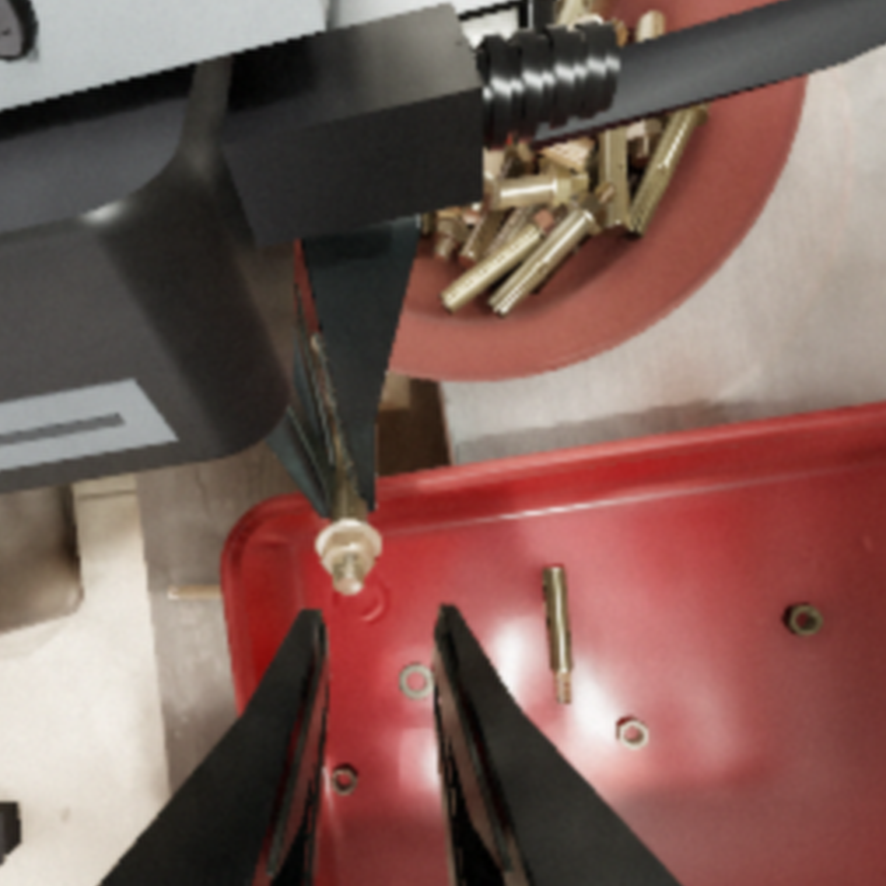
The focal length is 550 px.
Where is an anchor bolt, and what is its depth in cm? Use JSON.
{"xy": [639, 218], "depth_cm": 21.6}
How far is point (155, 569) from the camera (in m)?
0.382
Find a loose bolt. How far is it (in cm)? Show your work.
Pixel: (558, 632)
Edges: (553, 564), (564, 703)
Apparent size = sqrt((564 - 553)**2 + (703 - 564)**2) = 139 px
True size ~ 6.1 cm
Distance from the camera = focal length * true size / apparent size = 550 * 6.1 / 139 = 24.1 cm
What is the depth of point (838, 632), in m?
0.231
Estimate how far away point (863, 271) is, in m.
0.230
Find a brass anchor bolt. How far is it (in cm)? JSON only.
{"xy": [495, 271], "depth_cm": 22.7}
